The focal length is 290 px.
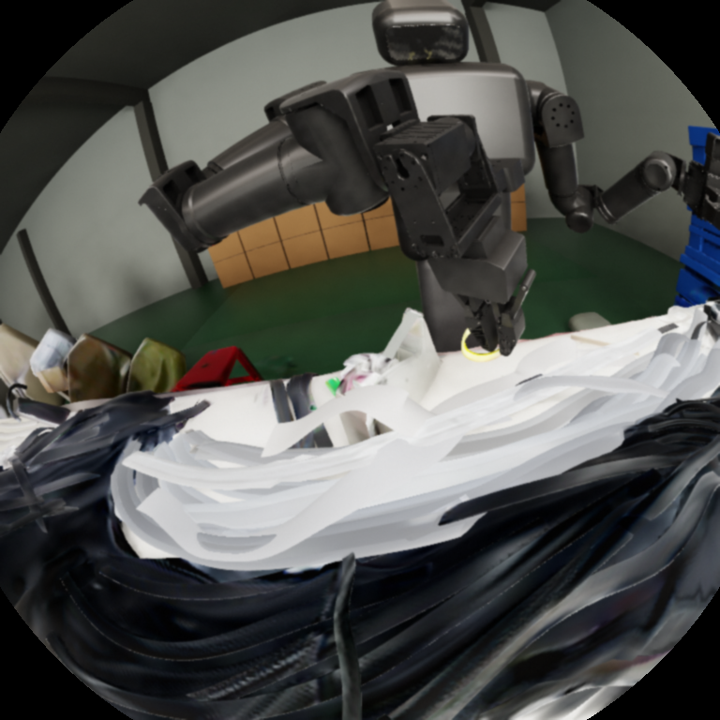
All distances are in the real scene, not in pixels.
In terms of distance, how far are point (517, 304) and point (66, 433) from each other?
0.706 meters

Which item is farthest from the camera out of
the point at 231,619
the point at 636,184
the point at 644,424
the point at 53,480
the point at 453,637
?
the point at 636,184

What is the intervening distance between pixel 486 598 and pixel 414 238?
262 mm

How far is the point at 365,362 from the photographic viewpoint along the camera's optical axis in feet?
1.198

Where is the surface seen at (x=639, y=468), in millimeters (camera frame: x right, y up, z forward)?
(243, -94, 159)

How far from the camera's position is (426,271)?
554 mm

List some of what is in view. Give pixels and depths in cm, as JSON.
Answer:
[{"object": "black straps", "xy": [301, 408], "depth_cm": 44.2}, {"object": "translucent grey strips", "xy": [451, 424], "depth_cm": 28.6}, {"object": "red plastic stool", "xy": [222, 363], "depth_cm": 130.8}]

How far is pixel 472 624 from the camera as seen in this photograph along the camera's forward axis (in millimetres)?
129

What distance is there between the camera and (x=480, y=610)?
0.135m

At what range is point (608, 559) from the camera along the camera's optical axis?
10.7 centimetres

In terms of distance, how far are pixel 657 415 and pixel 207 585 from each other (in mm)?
561

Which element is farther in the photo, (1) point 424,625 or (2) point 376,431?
(2) point 376,431

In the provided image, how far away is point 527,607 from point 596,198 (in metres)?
0.789

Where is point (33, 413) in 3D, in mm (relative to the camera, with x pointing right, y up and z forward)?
(-1033, -170, 495)

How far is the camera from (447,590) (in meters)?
0.148

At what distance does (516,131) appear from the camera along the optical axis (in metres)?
0.332

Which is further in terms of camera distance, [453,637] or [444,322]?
[444,322]

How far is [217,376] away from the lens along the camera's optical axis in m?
1.219
